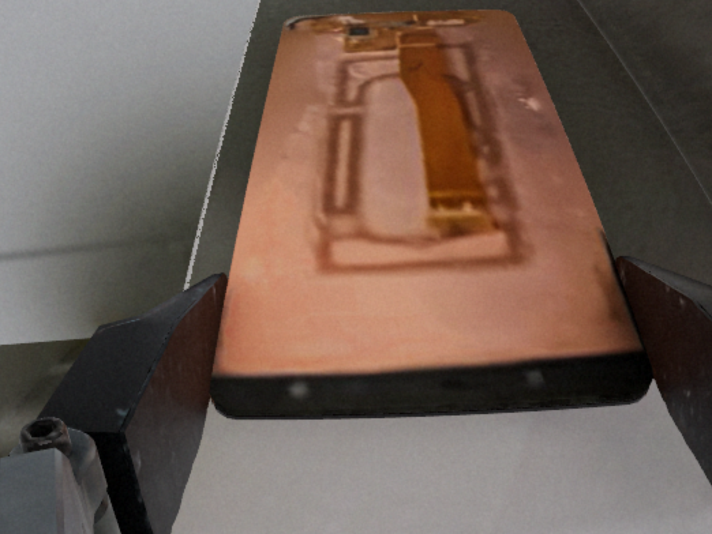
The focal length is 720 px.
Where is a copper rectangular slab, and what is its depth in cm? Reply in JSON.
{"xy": [404, 305], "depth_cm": 12.4}
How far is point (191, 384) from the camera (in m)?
0.102
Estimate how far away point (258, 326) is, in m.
0.122
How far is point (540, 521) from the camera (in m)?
0.104
